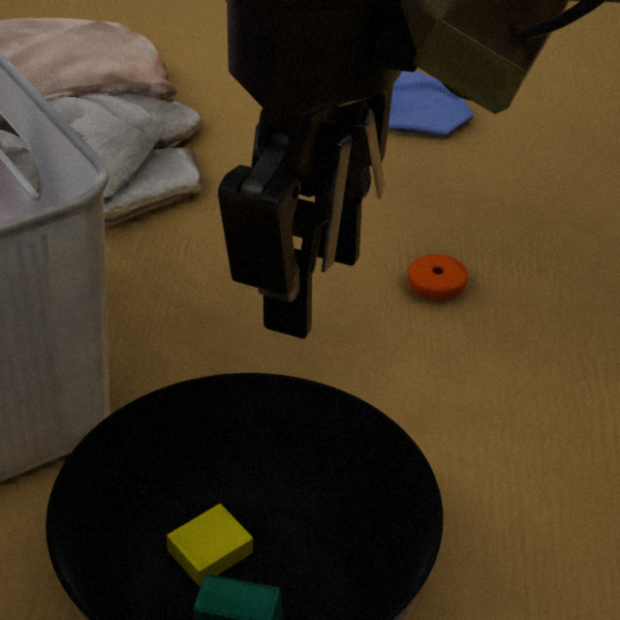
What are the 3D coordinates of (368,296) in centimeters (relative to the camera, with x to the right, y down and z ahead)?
(3.5, -0.8, 79.4)

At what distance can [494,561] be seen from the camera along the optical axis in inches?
25.06

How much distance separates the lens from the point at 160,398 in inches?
24.68

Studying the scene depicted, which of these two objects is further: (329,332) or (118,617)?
(329,332)

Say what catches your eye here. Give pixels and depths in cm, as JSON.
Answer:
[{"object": "yellow block", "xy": [192, 550], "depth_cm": 61.3}]

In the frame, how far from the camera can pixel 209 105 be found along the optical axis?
0.966 metres

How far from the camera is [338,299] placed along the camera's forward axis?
0.791 meters

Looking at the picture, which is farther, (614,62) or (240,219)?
(614,62)

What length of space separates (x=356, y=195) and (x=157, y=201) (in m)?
0.252

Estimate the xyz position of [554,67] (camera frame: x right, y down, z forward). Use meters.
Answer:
(0.189, -0.187, 1.017)

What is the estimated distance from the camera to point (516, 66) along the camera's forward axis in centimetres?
45.6

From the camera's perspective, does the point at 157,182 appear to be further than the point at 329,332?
Yes

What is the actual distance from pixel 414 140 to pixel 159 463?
0.381 metres

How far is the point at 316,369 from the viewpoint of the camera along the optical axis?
0.742 meters

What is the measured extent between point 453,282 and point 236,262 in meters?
0.262

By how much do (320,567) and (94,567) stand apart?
0.106 m

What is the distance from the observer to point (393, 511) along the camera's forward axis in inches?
24.25

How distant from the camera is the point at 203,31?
1.054 meters
